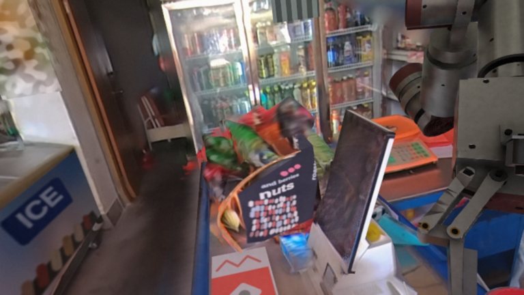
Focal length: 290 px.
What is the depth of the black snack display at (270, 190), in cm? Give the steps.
True size ~ 29.9 cm
Opposite edges: (217, 216), (316, 169)
Size in pixels = sqrt((316 - 217)**2 + (216 - 169)**2) = 110 px
Distance = focal length * true size / size in pixels = 290 * 29.9 / 110 = 78.8 cm
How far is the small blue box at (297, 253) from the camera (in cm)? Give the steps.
True size ~ 8.7 cm
Opposite edges: (288, 235), (305, 268)
Size in pixels = sqrt((305 - 288)**2 + (268 - 235)**2) = 37 px
Distance = focal length * true size / size in pixels = 290 * 8.7 / 37 = 68.2 cm
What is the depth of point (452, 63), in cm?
39.4
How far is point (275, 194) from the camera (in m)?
0.758
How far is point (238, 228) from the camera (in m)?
0.749
